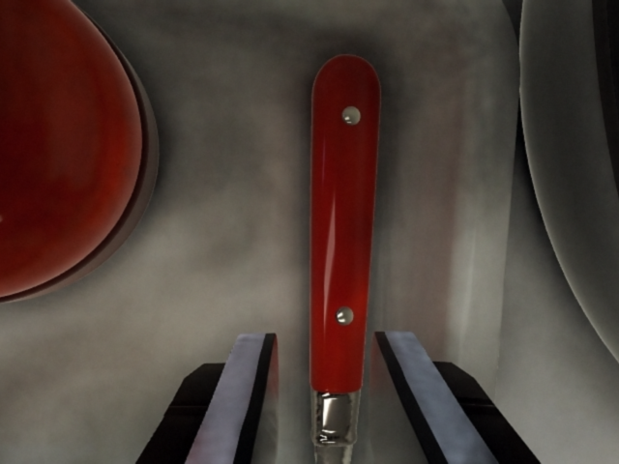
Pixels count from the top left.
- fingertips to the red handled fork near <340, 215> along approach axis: 3.5 cm
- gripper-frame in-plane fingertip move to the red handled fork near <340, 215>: 0.5 cm to the right and 2.7 cm up
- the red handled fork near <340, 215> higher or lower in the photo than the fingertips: Higher
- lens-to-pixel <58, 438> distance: 10.3 cm
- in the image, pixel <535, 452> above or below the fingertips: Below
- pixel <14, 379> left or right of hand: Left
